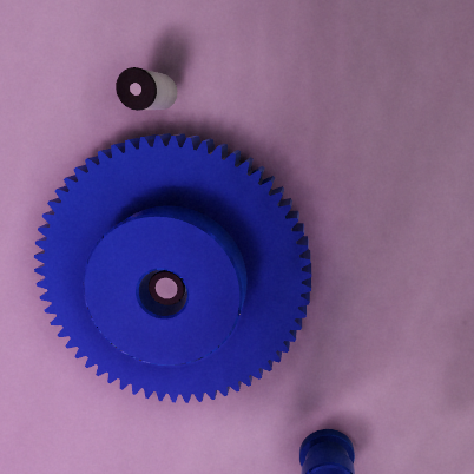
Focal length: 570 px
How wide is the large blue gear from the gripper's point of view? Answer in a sentence. The true width of the large blue gear is 62 mm.
At what distance from the camera does the large blue gear appear? Answer in a sentence. The distance from the camera to the large blue gear comes out to 117 mm.
